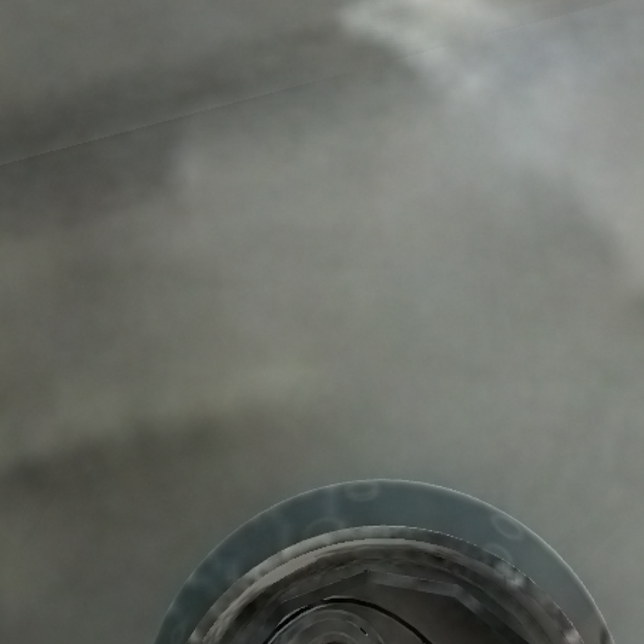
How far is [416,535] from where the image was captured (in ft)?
0.461

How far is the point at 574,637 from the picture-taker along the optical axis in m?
0.138

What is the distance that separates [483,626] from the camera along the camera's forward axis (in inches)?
5.62

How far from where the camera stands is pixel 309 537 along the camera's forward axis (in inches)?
5.81

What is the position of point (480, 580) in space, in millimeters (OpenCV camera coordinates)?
(20, 33, 146)

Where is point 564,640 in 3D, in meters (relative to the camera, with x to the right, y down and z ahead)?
(0.029, 0.038, 0.139)

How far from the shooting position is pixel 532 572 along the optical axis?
0.148 m

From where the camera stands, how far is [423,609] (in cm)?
14.3

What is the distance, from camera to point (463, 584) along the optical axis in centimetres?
14.4

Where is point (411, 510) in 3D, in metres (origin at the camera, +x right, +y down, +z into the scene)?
(0.011, 0.025, 0.151)

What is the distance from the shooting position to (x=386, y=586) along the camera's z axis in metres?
0.144

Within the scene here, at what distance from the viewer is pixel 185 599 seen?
0.155 meters
